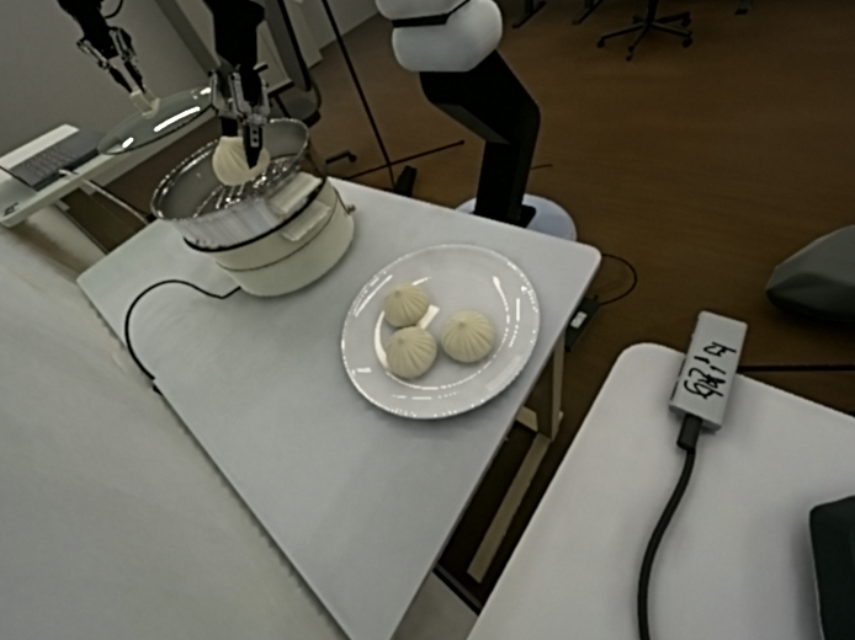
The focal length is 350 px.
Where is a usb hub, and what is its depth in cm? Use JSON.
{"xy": [709, 352], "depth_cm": 24.1}
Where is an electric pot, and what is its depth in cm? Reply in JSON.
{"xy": [325, 249], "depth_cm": 67.5}
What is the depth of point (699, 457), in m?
0.216
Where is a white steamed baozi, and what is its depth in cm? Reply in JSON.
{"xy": [232, 158], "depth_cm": 47.1}
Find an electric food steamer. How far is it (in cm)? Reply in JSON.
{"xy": [238, 254], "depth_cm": 60.0}
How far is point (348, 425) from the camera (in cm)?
49.4
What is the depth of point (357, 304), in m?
0.601
